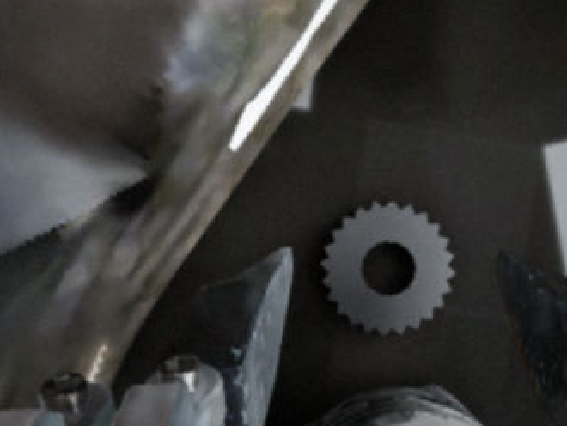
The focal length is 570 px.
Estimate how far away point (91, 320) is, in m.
0.143
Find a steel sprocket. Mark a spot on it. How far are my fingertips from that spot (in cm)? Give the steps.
Where the fingertips would meet: pixel (394, 259), depth ≈ 13.6 cm
Steel sprocket: pixel (423, 243), depth ≈ 16.5 cm
Ahead = object depth − fingertip depth = 16.5 − 13.6 = 2.9 cm
Right of the fingertips ≈ 1.1 cm
Down from the fingertips ≈ -0.5 cm
Straight-line distance = √(ahead² + right² + down²) = √(2.9² + 1.1² + (-0.5)²) = 3.1 cm
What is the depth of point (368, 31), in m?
0.170
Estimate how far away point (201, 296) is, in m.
0.096
